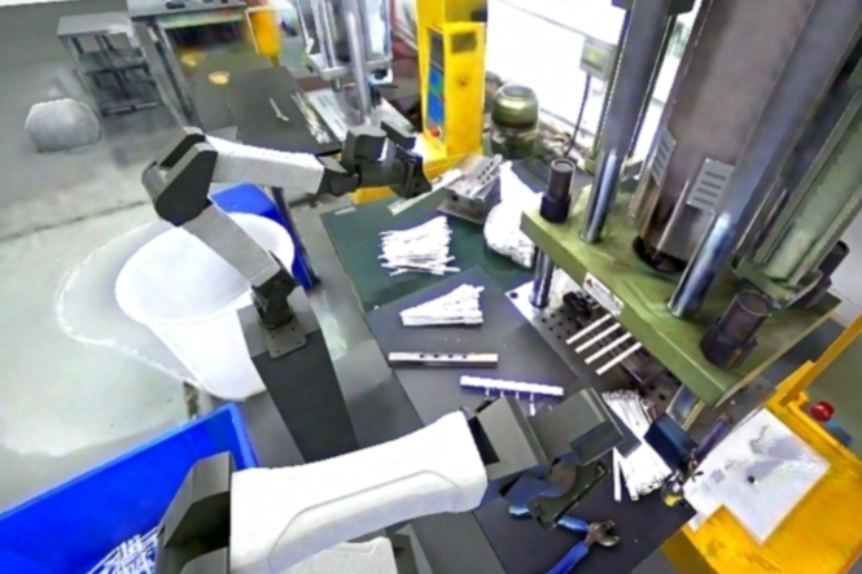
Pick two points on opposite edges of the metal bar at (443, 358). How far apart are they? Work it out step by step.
Real size: about 21.1 cm
Opposite edges: (389, 358), (497, 358)
Apparent size = 497 - 389 = 108 px
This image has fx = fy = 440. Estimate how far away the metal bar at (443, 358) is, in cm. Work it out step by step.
Distance from the camera = focal length * real size / apparent size = 440 * 21.1 / 108 = 86.0 cm
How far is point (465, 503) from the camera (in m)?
0.359
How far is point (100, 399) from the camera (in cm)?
177.6
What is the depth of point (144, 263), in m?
1.597
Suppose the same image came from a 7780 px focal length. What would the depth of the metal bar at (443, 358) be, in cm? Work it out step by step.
Distance from the camera = focal length * real size / apparent size = 7780 * 21.1 / 108 = 1520.0 cm
